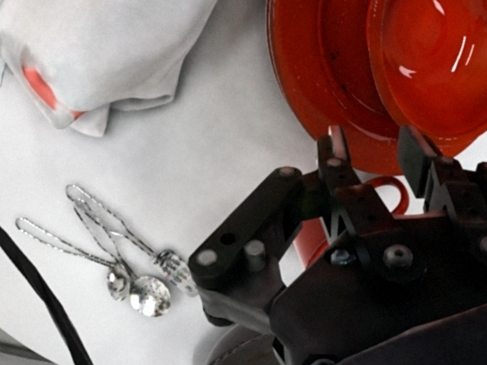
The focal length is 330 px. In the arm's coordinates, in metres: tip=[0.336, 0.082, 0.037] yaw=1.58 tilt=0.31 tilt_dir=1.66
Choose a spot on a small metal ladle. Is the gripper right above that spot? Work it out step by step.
Small metal ladle: at (120, 276)
Spot straight below the gripper: (319, 101)
Offset right in the image: about -0.193 m
Offset up in the image: about -0.156 m
Image right, in the arm's axes = (cos(yaw), sin(yaw)) = (cos(1.58), sin(1.58)) = (-0.009, 1.000)
Image up, in the arm's axes = (-sin(yaw), cos(yaw)) = (-1.000, -0.009)
Move = offset right * image right + offset up * image up = -0.193 * (-0.009, 1.000) + (-0.156) * (-1.000, -0.009) = (0.158, -0.192) m
New position = tip + move = (0.336, 0.082) + (0.158, -0.192) = (0.494, -0.110) m
Length of the move = sqrt(0.158^2 + (-0.192)^2) = 0.249 m
Lined up (within 0.02 m)? 0.249 >= 0.02, so no
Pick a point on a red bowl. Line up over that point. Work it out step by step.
Red bowl: at (430, 43)
Spot straight below the gripper: (319, 101)
Offset right in the image: about 0.105 m
Offset up in the image: about 0.040 m
Image right, in the arm's axes = (cos(yaw), sin(yaw)) = (cos(1.58), sin(1.58)) = (-0.009, 1.000)
Image up, in the arm's axes = (-sin(yaw), cos(yaw)) = (-1.000, -0.009)
Move = offset right * image right + offset up * image up = 0.105 * (-0.009, 1.000) + 0.040 * (-1.000, -0.009) = (-0.041, 0.105) m
New position = tip + move = (0.336, 0.082) + (-0.041, 0.105) = (0.295, 0.187) m
Length of the move = sqrt((-0.041)^2 + 0.105^2) = 0.113 m
Lined up before the move (within 0.02 m)? 0.113 >= 0.02, so no
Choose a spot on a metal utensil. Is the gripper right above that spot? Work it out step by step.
Metal utensil: at (132, 292)
Spot straight below the gripper: (319, 101)
Offset right in the image: about -0.190 m
Offset up in the image: about -0.183 m
Image right, in the arm's axes = (cos(yaw), sin(yaw)) = (cos(1.58), sin(1.58)) = (-0.009, 1.000)
Image up, in the arm's axes = (-sin(yaw), cos(yaw)) = (-1.000, -0.009)
Move = offset right * image right + offset up * image up = -0.190 * (-0.009, 1.000) + (-0.183) * (-1.000, -0.009) = (0.185, -0.188) m
New position = tip + move = (0.336, 0.082) + (0.185, -0.188) = (0.521, -0.106) m
Length of the move = sqrt(0.185^2 + (-0.188)^2) = 0.264 m
Lined up (within 0.02 m)? 0.264 >= 0.02, so no
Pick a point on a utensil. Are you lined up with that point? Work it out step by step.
Utensil: at (183, 266)
Spot straight below the gripper: (319, 101)
Offset right in the image: about -0.126 m
Offset up in the image: about -0.158 m
Image right, in the arm's axes = (cos(yaw), sin(yaw)) = (cos(1.58), sin(1.58)) = (-0.009, 1.000)
Image up, in the arm's axes = (-sin(yaw), cos(yaw)) = (-1.000, -0.009)
Move = offset right * image right + offset up * image up = -0.126 * (-0.009, 1.000) + (-0.158) * (-1.000, -0.009) = (0.159, -0.125) m
New position = tip + move = (0.336, 0.082) + (0.159, -0.125) = (0.495, -0.043) m
Length of the move = sqrt(0.159^2 + (-0.125)^2) = 0.202 m
Lined up (within 0.02 m)? 0.202 >= 0.02, so no
